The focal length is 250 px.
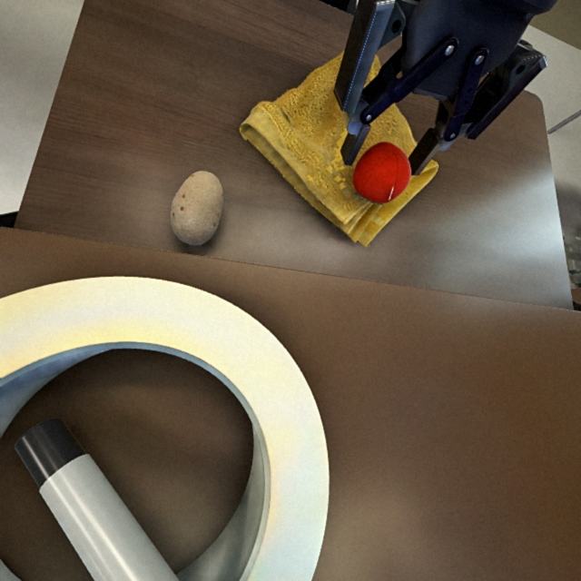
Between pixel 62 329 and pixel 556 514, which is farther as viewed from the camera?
pixel 556 514

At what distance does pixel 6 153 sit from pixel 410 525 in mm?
1333

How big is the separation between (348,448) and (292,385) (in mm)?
50

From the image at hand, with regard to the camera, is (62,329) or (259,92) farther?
(259,92)

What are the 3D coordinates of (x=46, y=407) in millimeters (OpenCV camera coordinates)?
(-76, 36, 76)

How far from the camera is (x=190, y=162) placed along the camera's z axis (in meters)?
0.234

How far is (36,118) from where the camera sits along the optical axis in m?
0.853

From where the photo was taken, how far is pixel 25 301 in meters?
0.059

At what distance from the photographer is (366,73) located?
0.166 m

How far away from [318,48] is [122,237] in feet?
1.048

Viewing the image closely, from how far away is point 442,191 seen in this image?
31.5 centimetres

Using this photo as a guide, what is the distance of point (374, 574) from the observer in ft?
0.308

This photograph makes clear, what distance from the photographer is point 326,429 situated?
0.098 meters

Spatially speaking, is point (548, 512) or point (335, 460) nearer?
point (335, 460)

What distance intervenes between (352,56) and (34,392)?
0.789 feet

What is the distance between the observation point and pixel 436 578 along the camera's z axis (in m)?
0.100

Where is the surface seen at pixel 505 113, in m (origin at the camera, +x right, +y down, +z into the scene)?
(0.329, -0.272, 0.378)
